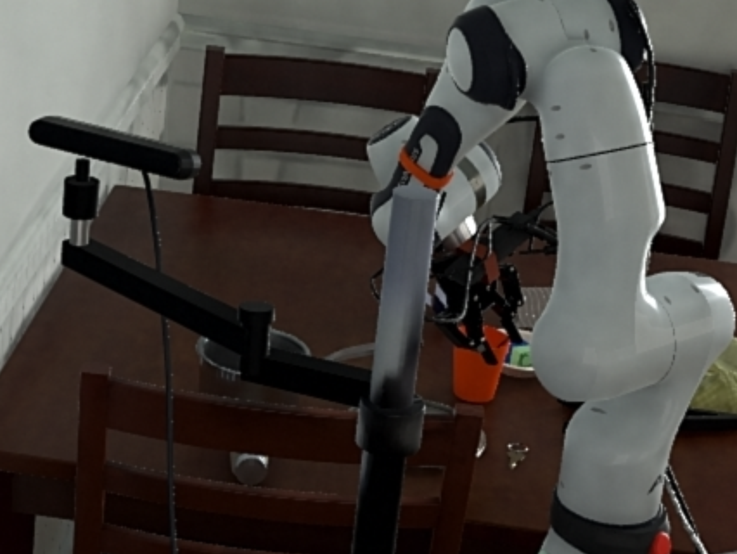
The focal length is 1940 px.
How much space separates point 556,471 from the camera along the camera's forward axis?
2586mm

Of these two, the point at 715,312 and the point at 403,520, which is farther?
the point at 403,520

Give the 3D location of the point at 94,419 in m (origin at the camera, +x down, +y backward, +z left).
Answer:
(0.169, -2.296, 0.324)

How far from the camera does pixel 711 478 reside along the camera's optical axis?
2.621 metres

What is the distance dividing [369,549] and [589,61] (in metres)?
0.578

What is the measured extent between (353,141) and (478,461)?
109.3 cm

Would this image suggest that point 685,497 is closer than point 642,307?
No

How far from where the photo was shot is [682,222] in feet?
12.875

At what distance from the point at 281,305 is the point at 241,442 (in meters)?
0.714

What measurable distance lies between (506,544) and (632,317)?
1.903 ft

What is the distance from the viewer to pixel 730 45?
12.398 ft

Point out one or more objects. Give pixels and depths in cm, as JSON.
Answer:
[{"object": "chair", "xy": [322, 77], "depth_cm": 352.7}]

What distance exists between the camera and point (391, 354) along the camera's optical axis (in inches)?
64.35

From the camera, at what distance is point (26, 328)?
9.177 feet

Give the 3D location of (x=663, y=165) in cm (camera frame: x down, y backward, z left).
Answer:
(-22.2, -388.2, -58.7)

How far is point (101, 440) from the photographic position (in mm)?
2314

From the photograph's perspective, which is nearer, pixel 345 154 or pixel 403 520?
pixel 403 520

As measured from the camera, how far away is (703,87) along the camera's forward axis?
147.69 inches
